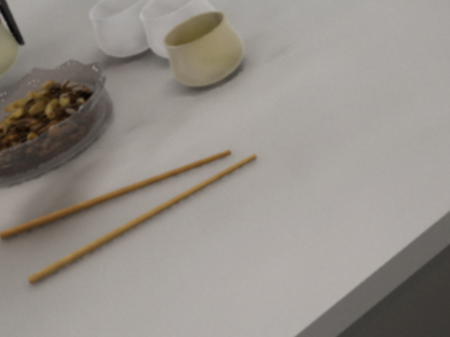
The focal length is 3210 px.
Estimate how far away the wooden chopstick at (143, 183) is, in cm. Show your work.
Actual size ≈ 24.2 cm
Edges: (0, 236), (230, 152)
Apparent size = √((230 − 0)² + (236 − 152)²) = 245 px
Distance = focal length × actual size ÷ apparent size = 3210 × 24.2 ÷ 245 = 317.1 cm
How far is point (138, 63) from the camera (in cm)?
335.9
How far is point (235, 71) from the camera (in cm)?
322.2
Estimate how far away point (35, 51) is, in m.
3.53
